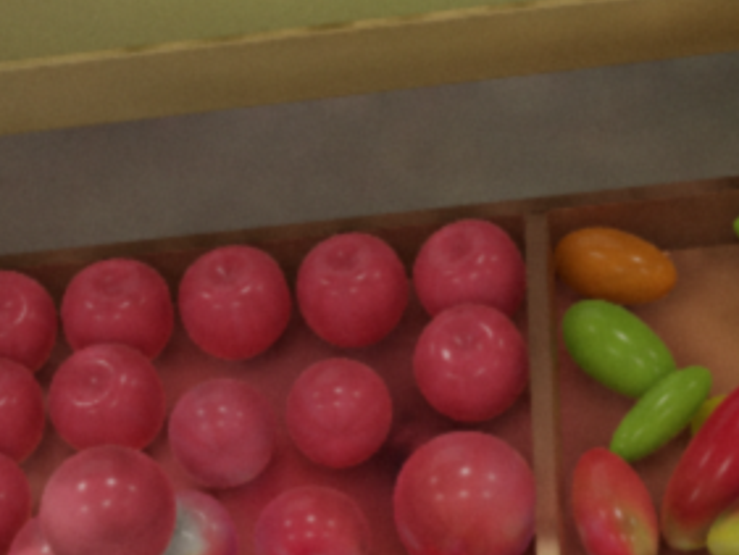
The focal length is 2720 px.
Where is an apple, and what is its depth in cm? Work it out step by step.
Location: (235, 322)
Endpoints: (234, 247), (234, 360)
Span in the image = 360 - 247 = 113 px
Real span ≈ 7.7 cm
Depth = focal length * real span / span in the image = 2720 * 7.7 / 113 = 185.3 cm
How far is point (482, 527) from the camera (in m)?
1.669
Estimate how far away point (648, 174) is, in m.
2.004
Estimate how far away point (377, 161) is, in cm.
199.5
